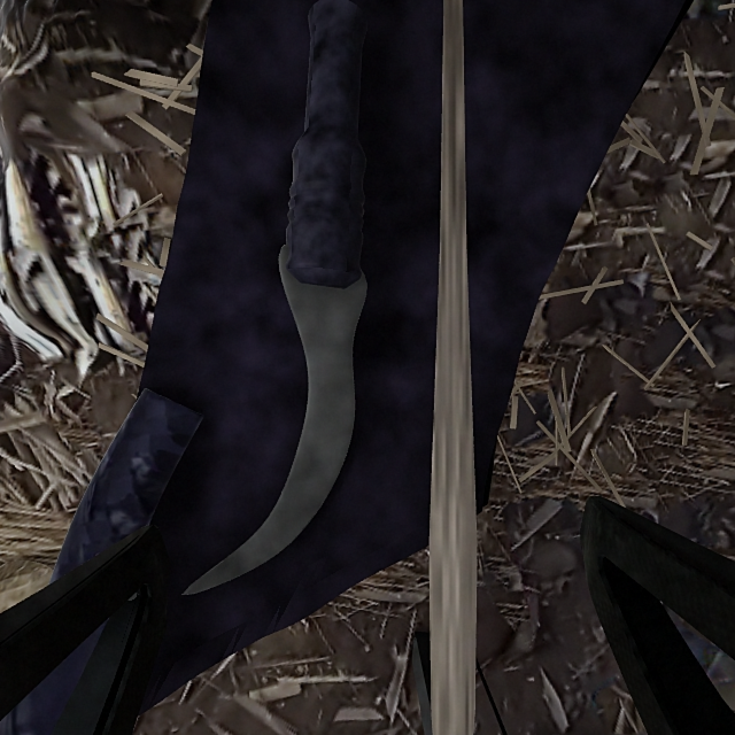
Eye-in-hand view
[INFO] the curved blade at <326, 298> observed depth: 21.2 cm.
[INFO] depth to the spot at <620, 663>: 8.0 cm.
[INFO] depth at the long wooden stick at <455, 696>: 19.5 cm.
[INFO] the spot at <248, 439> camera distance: 23.5 cm.
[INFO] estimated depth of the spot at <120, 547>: 8.4 cm.
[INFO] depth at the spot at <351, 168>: 19.8 cm.
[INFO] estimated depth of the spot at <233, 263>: 23.6 cm.
